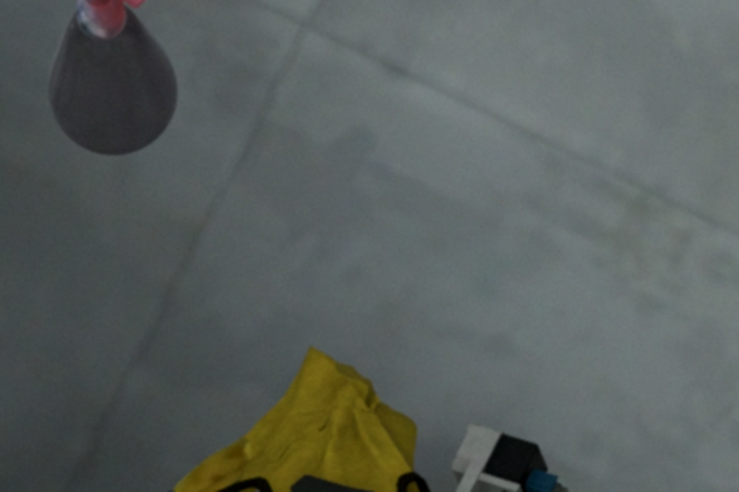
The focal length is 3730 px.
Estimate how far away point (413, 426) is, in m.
2.279
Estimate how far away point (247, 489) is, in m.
2.234
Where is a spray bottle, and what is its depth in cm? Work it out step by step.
Pixel: (98, 117)
Edges: (48, 91), (175, 71)
Size in pixels = √((175 − 48)² + (91 − 71)²) = 129 px
Actual size ≈ 8.5 cm
Distance from the camera = focal length × actual size ÷ size in pixels = 3730 × 8.5 ÷ 129 = 245.8 cm
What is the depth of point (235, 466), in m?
2.264
